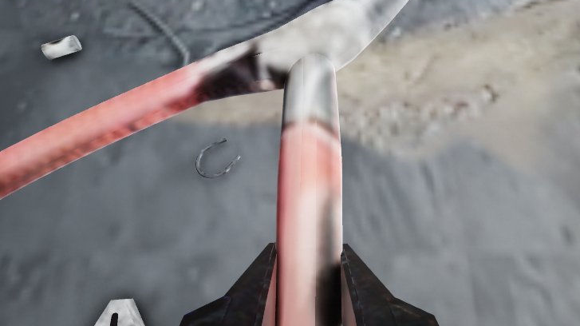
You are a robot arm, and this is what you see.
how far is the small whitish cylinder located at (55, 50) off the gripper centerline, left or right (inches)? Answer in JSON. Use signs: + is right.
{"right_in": -5.7}

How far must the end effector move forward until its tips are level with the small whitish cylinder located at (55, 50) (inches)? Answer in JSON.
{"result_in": 5.2}

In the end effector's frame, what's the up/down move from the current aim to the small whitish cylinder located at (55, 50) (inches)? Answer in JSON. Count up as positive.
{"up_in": 1.9}

